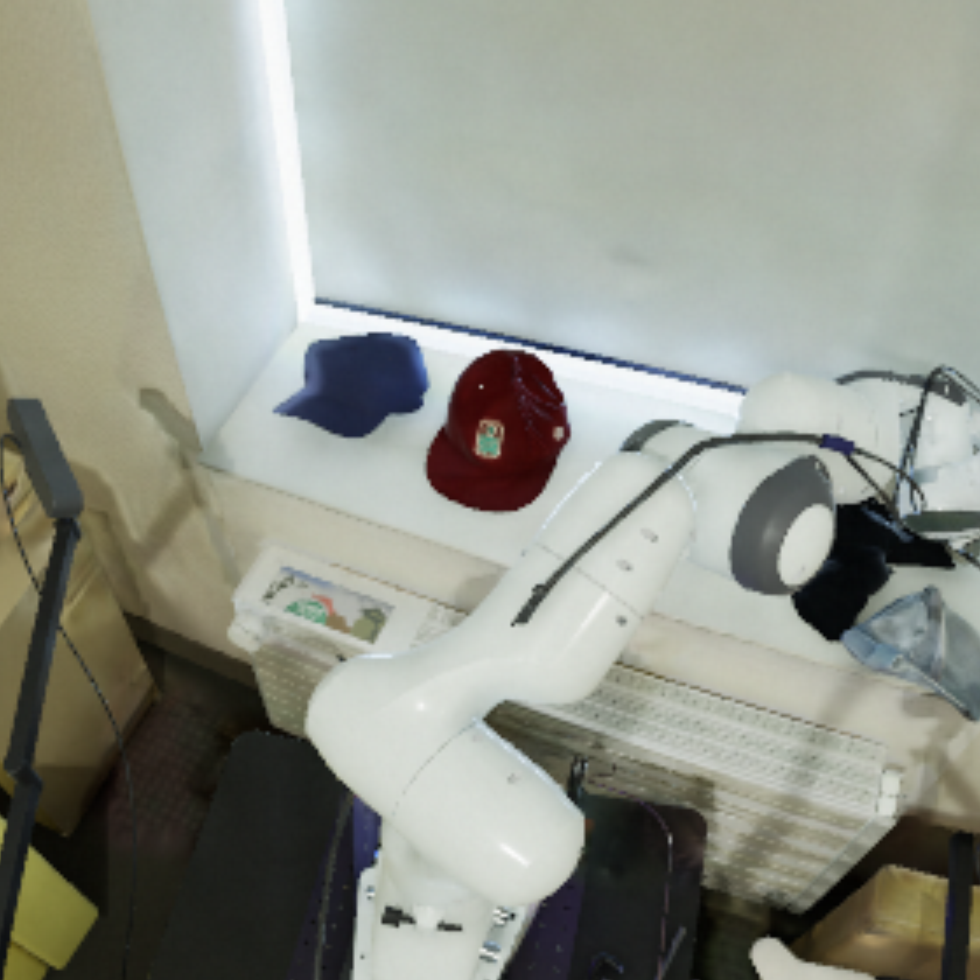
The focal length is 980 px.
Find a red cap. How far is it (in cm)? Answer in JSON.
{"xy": [519, 390], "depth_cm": 145.6}
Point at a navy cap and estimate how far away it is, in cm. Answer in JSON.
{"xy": [351, 397], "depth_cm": 149.3}
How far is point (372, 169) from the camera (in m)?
1.46
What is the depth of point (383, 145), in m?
1.42
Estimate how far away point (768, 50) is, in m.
1.09
